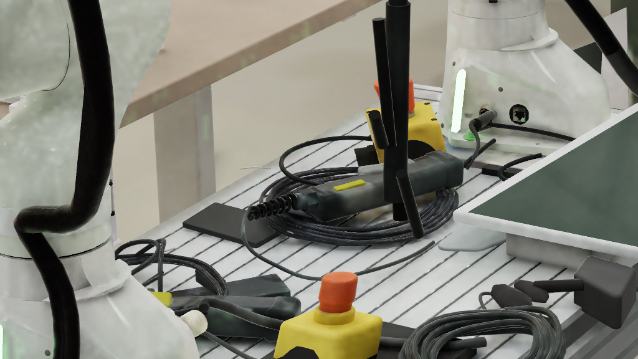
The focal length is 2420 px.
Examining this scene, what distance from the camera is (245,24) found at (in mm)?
2766

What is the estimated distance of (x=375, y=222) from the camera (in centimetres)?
254.3

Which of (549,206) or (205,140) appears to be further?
(205,140)

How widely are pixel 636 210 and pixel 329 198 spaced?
31.9 cm

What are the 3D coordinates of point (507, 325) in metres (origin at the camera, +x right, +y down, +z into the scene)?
(0.174, 0.135, 2.243)

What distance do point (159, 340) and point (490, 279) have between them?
444mm

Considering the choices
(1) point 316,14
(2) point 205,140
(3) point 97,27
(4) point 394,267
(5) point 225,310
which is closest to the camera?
(3) point 97,27

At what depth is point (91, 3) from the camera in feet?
5.959

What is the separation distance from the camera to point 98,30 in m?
1.827

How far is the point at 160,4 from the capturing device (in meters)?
2.067

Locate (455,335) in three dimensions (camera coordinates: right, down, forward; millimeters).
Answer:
(125, 142, 2215)

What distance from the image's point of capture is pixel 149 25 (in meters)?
2.062

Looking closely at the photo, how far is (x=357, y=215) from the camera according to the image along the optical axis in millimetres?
2578

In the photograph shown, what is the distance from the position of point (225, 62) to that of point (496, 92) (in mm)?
311

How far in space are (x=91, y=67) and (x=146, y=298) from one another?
329 mm

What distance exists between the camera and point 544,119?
270.9 centimetres
